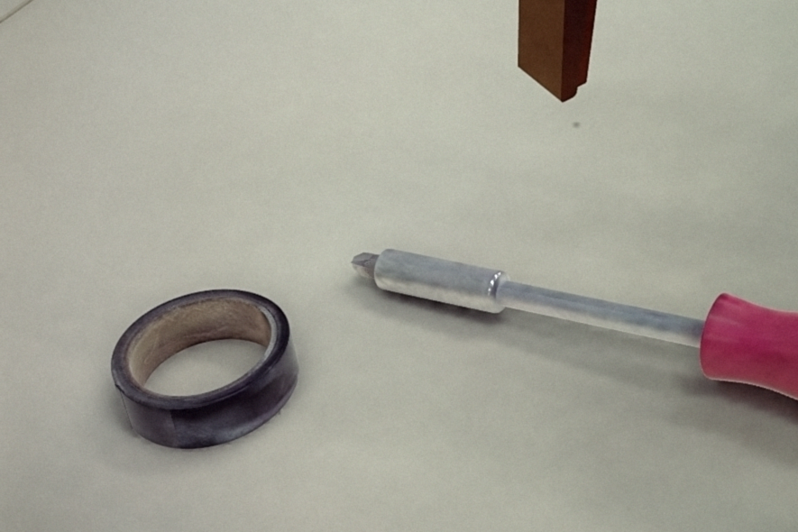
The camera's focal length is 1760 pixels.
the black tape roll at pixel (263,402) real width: 0.041 m
